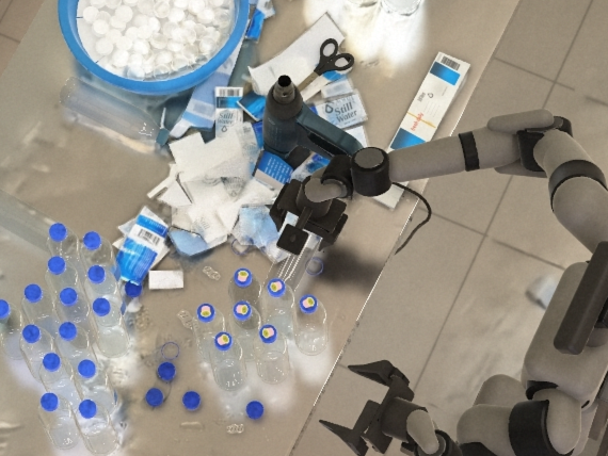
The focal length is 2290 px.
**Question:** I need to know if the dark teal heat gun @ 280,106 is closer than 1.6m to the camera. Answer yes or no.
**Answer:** No.

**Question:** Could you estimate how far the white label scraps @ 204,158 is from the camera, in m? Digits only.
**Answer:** 3.97

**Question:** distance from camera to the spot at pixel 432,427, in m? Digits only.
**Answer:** 3.23

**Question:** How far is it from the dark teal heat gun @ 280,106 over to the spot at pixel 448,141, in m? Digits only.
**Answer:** 0.30

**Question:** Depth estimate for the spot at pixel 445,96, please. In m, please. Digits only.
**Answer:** 4.00

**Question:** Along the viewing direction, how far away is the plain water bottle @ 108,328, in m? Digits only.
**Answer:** 3.71

